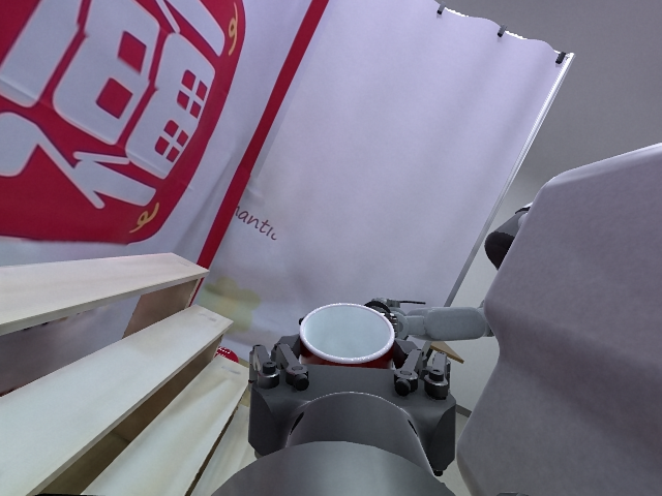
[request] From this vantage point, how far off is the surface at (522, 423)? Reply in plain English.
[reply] The camera is separated from the surface at (522, 423) by 218mm.
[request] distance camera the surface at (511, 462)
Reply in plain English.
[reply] In camera coordinates, the surface at (511, 462) has a depth of 212mm.
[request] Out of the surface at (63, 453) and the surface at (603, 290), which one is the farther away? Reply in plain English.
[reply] As for the surface at (63, 453) and the surface at (603, 290), the farther away is the surface at (603, 290).
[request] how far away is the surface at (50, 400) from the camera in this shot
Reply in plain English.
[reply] Relative to the camera, the surface at (50, 400) sits at a depth of 175mm.
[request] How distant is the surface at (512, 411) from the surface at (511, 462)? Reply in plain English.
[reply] Between the surface at (511, 462) and the surface at (512, 411), the distance is 39mm.
